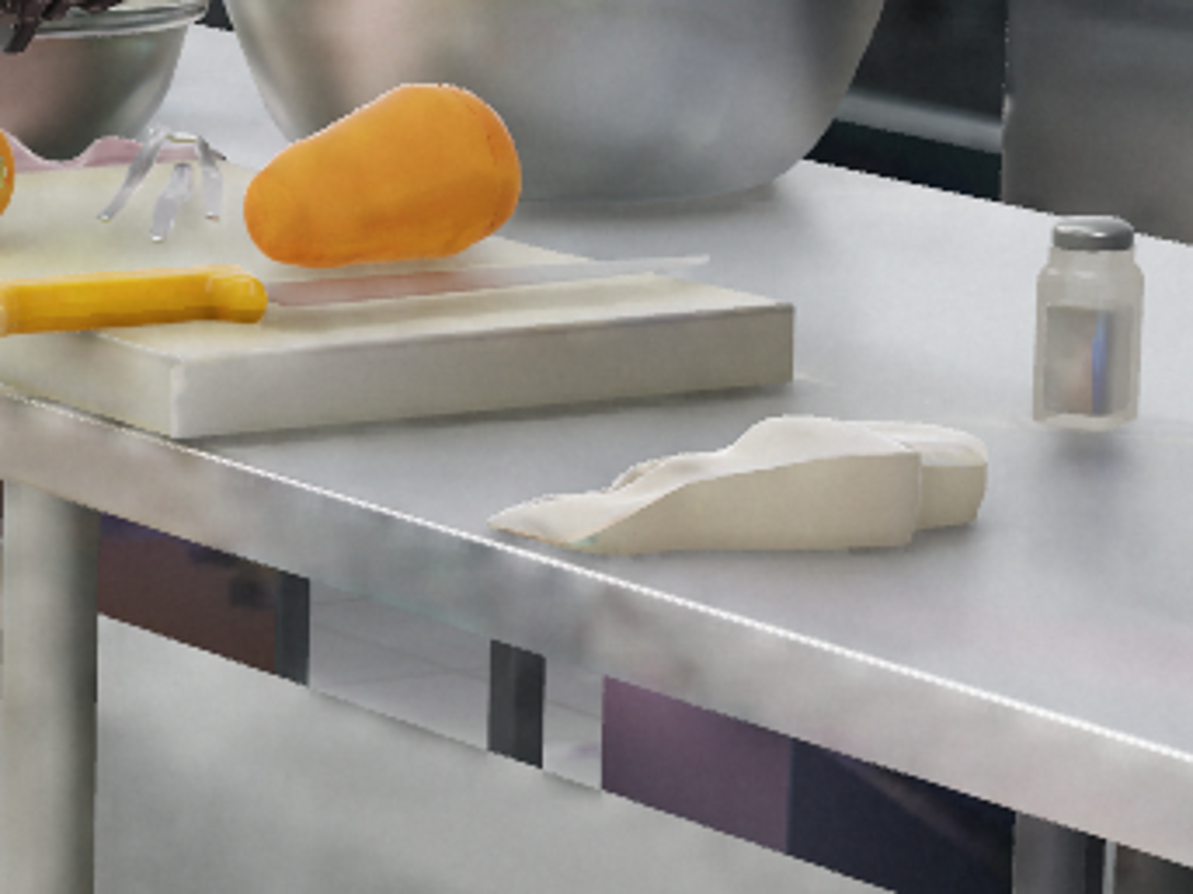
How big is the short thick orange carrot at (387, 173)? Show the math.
True span ≈ 10.8 cm
Endpoints: (246, 187), (497, 163)
Apparent span = √((497 − 246)² + (187 − 163)²) = 252 px
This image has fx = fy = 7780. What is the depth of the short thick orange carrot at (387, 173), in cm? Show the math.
Distance from the camera = focal length × true span / apparent span = 7780 × 10.8 / 252 = 333.4 cm
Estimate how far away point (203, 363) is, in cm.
308.8
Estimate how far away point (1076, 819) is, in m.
2.62
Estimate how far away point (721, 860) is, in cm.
387.0
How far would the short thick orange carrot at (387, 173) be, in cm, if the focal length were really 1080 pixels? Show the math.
Distance from the camera = focal length × true span / apparent span = 1080 × 10.8 / 252 = 46.3 cm
